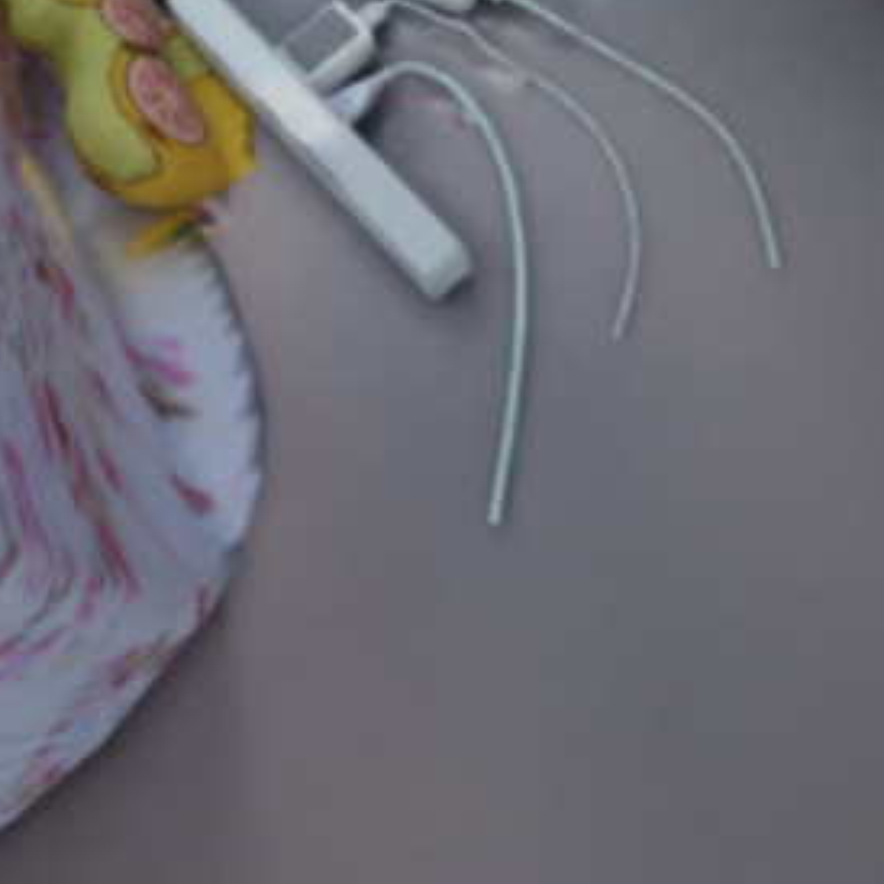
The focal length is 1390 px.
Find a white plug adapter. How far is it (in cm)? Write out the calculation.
Location: (327, 62)
Edge pixels: (305, 23), (354, 72)
Size in pixels = sqrt((354 - 305)^2 + (72 - 23)^2) = 69 px
Physical size ≈ 4.4 cm
Distance = focal length * physical size / size in pixels = 1390 * 4.4 / 69 = 88.6 cm
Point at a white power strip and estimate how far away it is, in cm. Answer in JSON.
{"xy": [250, 62], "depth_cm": 86.8}
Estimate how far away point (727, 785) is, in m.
0.713
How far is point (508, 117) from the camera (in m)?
0.875
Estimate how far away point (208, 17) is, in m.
0.885
